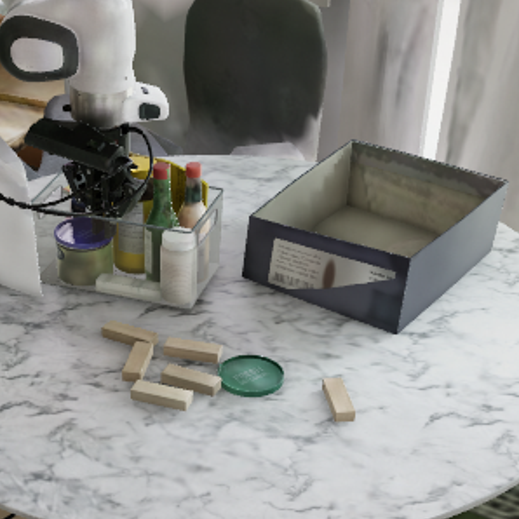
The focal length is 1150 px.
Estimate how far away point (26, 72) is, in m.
1.48
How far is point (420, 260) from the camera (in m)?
1.56
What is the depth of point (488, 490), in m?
1.33
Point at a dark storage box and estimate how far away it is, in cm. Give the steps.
Pixel: (324, 229)
Edge pixels: (263, 205), (477, 264)
Apparent span = √((477 - 263)² + (264 - 205)²) = 222 px
True span ≈ 33.6 cm
Distance from the camera = focal length × true span / apparent span = 1150 × 33.6 / 222 = 174.1 cm
